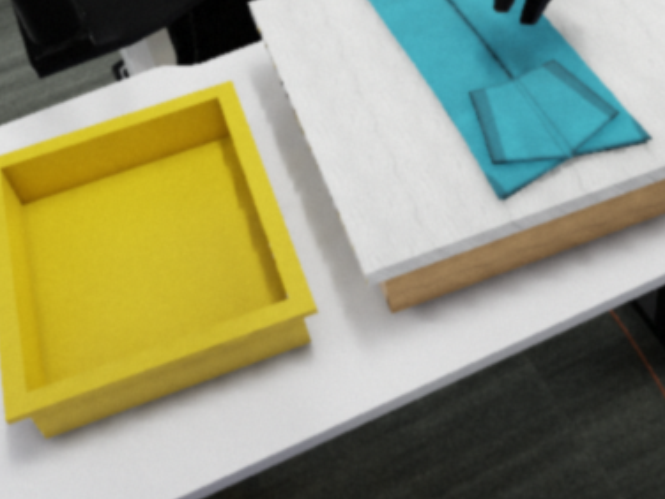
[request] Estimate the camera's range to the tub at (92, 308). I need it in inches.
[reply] 44.6 inches
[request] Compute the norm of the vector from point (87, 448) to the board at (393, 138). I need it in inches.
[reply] 16.9 inches
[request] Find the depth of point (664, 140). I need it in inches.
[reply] 40.0 inches
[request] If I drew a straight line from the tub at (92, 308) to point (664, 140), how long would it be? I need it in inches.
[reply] 24.4 inches
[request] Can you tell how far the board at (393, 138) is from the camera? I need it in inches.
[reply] 42.4 inches
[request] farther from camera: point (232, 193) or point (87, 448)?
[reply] point (232, 193)
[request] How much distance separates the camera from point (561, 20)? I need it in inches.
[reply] 45.2 inches
